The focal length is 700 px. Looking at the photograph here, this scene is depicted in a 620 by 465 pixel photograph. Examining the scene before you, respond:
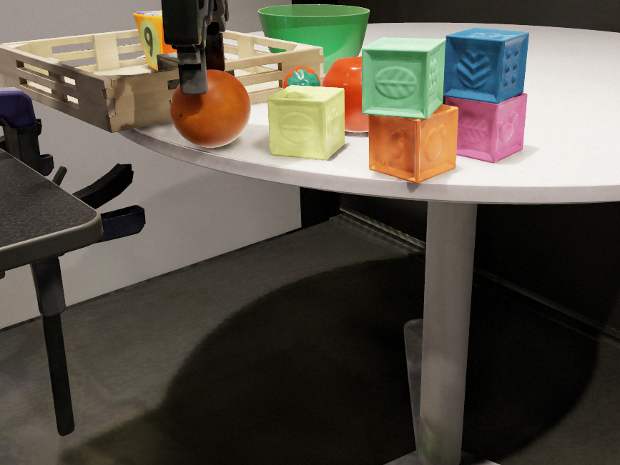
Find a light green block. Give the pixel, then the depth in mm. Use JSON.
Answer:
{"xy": [314, 121], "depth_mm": 615}

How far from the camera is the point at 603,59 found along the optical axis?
1051mm

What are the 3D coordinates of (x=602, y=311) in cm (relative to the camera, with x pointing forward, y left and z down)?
(167.0, -71.2, 19.2)

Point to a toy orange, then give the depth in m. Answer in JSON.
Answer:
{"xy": [189, 115], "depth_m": 0.629}

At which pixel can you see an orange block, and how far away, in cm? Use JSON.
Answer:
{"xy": [397, 143], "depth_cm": 56.7}

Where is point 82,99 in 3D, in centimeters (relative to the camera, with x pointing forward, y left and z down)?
(74.9, 23.5, -13.9)

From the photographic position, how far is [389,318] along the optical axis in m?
1.81

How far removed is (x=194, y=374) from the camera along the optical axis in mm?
1611

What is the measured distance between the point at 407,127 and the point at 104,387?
1221 mm

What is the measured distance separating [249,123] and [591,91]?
17.07 inches

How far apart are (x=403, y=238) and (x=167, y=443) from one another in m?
1.04

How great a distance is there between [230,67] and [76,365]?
1094mm

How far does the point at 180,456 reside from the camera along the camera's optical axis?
53.93 inches

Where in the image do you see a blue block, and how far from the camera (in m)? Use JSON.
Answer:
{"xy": [468, 65], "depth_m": 0.588}

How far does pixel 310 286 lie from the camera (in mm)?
1980

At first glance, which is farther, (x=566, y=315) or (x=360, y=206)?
(x=360, y=206)

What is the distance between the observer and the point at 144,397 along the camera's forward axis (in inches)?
60.68

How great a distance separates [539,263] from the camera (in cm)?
178.5

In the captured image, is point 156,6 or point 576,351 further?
point 156,6

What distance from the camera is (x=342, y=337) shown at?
173.3 centimetres

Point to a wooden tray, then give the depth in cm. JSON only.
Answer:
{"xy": [42, 76], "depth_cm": 82.2}
